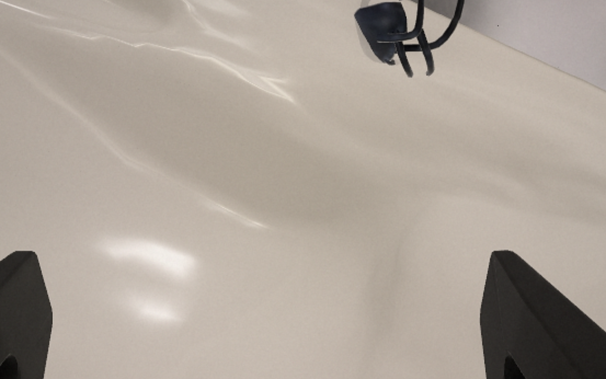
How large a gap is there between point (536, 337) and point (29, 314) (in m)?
0.067

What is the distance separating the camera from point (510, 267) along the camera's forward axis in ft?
0.349

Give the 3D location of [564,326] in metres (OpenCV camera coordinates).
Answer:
(0.029, 0.015, 0.090)

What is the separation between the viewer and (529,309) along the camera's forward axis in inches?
3.74

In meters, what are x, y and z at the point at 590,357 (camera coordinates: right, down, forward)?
(0.030, 0.017, 0.083)

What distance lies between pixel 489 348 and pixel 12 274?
0.066 metres

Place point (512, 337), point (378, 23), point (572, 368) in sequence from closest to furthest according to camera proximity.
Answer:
point (572, 368) → point (512, 337) → point (378, 23)

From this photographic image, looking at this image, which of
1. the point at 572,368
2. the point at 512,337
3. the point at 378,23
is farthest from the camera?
the point at 378,23

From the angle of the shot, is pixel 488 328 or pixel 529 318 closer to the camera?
pixel 529 318

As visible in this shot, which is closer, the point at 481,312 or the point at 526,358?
the point at 526,358

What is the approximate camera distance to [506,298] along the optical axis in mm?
105

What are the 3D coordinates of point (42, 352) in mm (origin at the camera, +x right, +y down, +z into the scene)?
(-38, 23, 117)

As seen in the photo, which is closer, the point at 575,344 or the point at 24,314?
the point at 575,344

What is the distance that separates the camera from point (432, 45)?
0.774 feet

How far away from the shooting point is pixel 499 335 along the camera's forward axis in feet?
0.360

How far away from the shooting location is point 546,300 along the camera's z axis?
9.7 centimetres

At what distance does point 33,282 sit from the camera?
0.113 m

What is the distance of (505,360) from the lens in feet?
0.350

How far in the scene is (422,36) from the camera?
0.230 metres
